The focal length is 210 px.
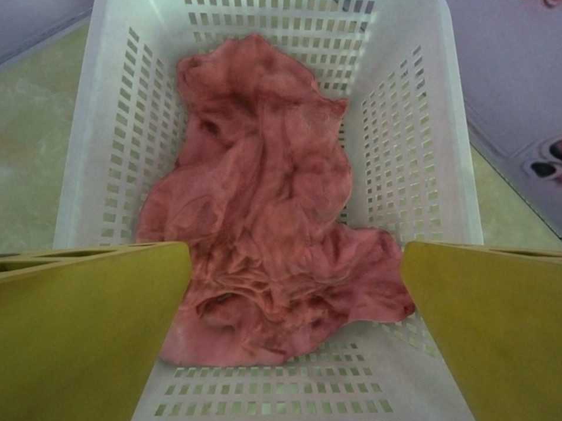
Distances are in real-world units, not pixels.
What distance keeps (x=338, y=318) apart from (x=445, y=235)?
117 millimetres

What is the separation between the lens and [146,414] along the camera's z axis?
5.30 inches

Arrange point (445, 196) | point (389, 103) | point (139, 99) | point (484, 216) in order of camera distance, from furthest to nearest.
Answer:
point (484, 216), point (389, 103), point (139, 99), point (445, 196)

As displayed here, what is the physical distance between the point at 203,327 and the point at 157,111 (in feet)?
0.68

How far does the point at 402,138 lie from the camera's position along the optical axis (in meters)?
0.19

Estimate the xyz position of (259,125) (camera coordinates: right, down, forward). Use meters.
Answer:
(-0.022, -0.087, 0.216)

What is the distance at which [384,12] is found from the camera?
0.18 metres

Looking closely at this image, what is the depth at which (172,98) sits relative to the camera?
0.688 feet

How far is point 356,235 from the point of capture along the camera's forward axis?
0.21 metres

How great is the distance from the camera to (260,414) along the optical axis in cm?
13.6

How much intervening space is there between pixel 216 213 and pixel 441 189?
170 millimetres

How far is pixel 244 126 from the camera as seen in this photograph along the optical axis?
221mm

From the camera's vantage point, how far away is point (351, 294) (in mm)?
199

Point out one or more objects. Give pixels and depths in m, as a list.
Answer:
- white plastic bin [157, 26]: 0.187 m

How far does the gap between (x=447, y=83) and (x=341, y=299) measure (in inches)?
7.73

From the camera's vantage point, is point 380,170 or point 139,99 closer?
point 139,99

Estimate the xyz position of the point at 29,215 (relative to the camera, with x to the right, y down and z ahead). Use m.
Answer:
(-0.275, 0.006, 0.229)

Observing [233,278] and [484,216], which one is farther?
[484,216]
